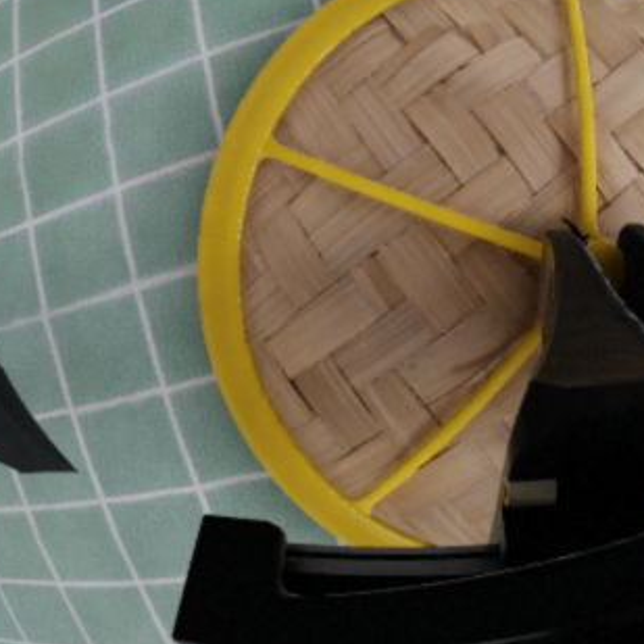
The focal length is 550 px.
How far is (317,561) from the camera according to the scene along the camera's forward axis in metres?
0.071

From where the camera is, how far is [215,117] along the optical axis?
19.0 centimetres

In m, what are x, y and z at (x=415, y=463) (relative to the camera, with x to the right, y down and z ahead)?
(0.025, 0.040, 0.148)

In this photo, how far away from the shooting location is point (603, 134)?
0.404 ft

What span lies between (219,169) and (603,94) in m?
0.114

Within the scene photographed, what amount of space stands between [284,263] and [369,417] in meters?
0.049

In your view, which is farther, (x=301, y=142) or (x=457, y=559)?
(x=301, y=142)

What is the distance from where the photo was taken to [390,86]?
14.0 cm

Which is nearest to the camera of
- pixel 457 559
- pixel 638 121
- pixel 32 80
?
pixel 457 559

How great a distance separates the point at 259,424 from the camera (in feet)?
0.540

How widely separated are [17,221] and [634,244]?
8.96 inches

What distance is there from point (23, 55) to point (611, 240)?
0.249 metres

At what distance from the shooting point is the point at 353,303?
0.476ft

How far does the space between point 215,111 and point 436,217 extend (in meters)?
0.104

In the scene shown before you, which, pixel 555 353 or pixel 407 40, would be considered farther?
pixel 407 40

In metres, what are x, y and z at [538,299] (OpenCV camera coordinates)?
(0.052, -0.004, 0.125)

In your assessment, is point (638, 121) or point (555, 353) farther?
point (638, 121)

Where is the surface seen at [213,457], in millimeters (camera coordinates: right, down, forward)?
(-41, 52, 201)

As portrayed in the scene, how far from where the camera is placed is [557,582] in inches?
1.82

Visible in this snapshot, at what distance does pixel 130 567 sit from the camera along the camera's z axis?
214mm

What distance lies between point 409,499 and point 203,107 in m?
0.153

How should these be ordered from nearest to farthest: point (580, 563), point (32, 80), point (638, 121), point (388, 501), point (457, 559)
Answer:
point (580, 563), point (457, 559), point (638, 121), point (388, 501), point (32, 80)

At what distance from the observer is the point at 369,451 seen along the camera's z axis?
0.155 metres
